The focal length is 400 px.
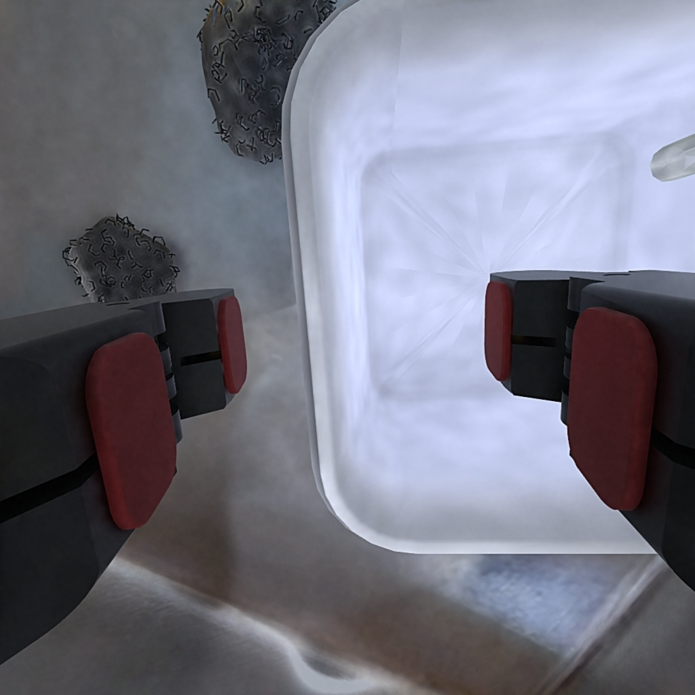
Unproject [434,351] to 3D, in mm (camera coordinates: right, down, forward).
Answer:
(52, 3, 237)

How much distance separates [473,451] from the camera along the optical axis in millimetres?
186

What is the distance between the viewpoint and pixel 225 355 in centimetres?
13.5

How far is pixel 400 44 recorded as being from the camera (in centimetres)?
11.6

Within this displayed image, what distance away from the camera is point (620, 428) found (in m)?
0.066

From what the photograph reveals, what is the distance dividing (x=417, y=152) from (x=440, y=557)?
0.254 meters

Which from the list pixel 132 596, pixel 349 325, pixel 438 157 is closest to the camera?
pixel 349 325

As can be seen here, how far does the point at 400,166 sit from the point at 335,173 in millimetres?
81

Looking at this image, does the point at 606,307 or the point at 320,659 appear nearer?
the point at 606,307

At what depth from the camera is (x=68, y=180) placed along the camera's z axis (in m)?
0.217

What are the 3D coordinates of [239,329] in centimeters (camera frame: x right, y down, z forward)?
(-4.2, -0.7, 15.4)

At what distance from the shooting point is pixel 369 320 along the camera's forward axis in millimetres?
232

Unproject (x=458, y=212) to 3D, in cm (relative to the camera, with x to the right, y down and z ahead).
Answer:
(6.1, -7.4, 21.8)

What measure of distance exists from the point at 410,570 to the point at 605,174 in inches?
10.53

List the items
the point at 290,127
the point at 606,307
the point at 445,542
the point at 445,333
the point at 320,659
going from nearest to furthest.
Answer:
the point at 606,307 → the point at 290,127 → the point at 445,542 → the point at 445,333 → the point at 320,659

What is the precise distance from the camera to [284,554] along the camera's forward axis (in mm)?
272

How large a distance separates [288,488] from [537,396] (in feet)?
0.611

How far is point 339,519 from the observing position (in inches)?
5.67

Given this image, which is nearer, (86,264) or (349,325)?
(349,325)

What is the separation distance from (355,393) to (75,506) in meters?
0.130

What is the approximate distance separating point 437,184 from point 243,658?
312 millimetres

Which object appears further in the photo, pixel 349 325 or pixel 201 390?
pixel 349 325

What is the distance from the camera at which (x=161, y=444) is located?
0.275 feet
